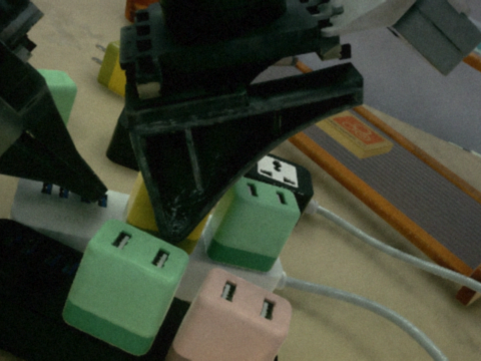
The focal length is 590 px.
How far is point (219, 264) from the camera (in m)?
0.339
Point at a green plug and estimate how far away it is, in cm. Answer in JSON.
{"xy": [243, 214], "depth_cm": 32.0}
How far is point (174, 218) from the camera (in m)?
0.294
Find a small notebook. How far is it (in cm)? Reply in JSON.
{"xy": [357, 135], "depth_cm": 59.6}
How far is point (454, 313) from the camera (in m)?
0.459
